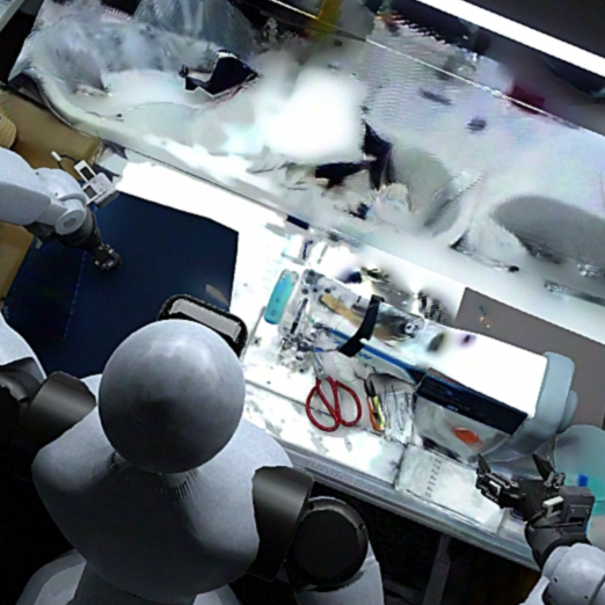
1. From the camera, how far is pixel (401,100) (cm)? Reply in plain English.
Close to 216.8cm.
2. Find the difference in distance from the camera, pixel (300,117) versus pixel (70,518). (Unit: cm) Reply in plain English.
Around 96.9cm, I think.
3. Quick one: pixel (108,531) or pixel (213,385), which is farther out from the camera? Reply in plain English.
Pixel (108,531) is further.
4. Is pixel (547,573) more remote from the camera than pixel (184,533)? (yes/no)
yes
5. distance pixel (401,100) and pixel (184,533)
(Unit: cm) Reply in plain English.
I get 136.4cm.
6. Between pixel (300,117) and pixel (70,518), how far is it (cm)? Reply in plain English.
roughly 119.1cm
